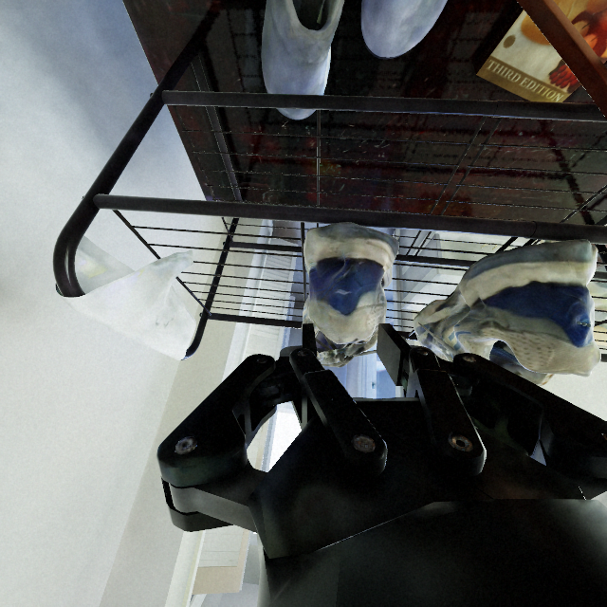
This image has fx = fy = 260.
In the wrist cam, what up/down offset separates the end effector's pointing axis from the wooden clothes hanger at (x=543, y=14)? Report lengths in centimetres. Positive means up. 24.9
Give me the fingertip distance to the black metal shoe rack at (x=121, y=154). Report lengths in centimetres. 29.4
What translation, sideways and vertical only, points the jaws at the point at (x=347, y=312)? Report lengths in centimetres. Positive means right and up. 0.7, 0.6
How far is the wooden clothes hanger laterally from where the fingertips are? Report lengths in centimetres. Positive means right. 19.2
Question for the scene: gripper goes 20 centimeters ahead in its facing direction — is the wooden clothes hanger still beyond it? Answer yes or no. no
